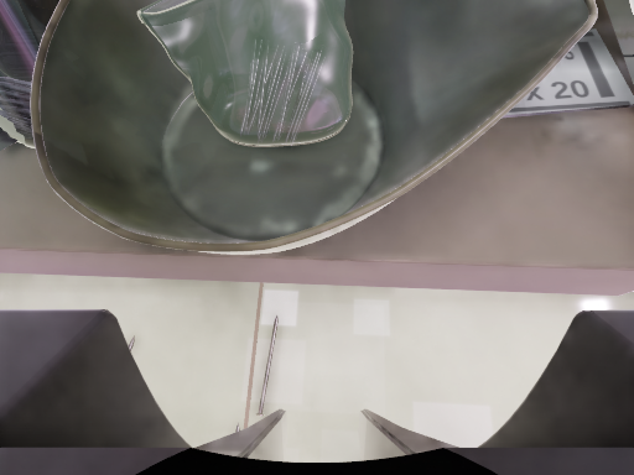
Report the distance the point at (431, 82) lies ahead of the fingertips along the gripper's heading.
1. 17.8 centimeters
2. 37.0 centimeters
1
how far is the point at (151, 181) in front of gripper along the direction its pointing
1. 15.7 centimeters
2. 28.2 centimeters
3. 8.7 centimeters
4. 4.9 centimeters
1
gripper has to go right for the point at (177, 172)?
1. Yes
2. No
2
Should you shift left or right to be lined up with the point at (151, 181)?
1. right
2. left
2
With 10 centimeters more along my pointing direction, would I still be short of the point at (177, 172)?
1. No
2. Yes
2
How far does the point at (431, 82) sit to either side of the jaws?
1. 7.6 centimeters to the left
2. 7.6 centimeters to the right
2
